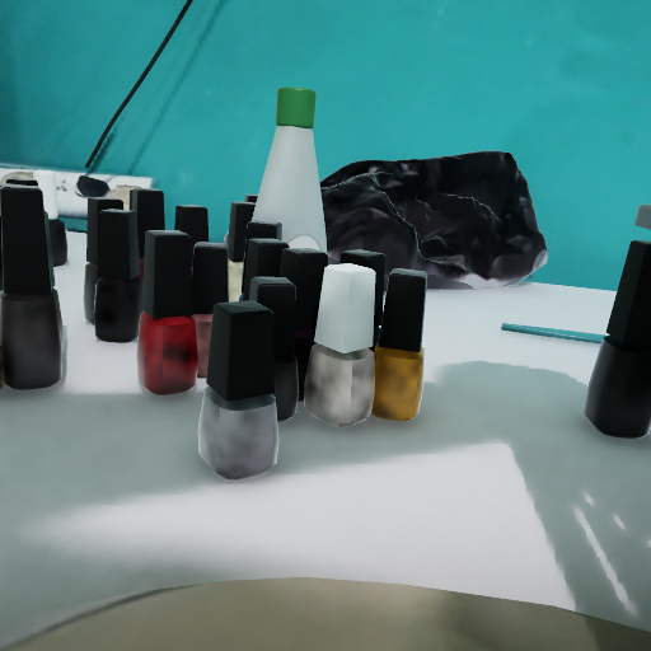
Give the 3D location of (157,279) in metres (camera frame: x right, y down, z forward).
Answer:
(-0.076, -0.021, 0.265)

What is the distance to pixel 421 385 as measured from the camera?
26.9cm

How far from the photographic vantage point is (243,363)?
20.4 centimetres

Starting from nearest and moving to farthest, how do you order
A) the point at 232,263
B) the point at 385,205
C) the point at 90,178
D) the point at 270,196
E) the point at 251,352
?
the point at 251,352 < the point at 270,196 < the point at 232,263 < the point at 385,205 < the point at 90,178

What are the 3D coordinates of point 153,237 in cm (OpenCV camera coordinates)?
(-7.7, -4.0, 26.3)

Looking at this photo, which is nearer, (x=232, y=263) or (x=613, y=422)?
(x=613, y=422)

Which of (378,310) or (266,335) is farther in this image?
(378,310)

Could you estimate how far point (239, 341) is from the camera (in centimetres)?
20.1

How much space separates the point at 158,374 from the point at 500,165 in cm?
43.8

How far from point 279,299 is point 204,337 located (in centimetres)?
6.5

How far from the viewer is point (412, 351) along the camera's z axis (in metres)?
0.266

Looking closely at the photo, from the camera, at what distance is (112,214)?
32.9 centimetres

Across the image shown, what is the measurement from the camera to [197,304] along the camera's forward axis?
29.5 centimetres

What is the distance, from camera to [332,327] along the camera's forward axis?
254mm

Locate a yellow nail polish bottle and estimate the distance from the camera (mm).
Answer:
[404, 379], 264 mm

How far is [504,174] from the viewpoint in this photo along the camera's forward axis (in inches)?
23.32

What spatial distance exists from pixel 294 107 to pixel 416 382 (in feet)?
0.578

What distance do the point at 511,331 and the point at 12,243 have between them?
0.335 m
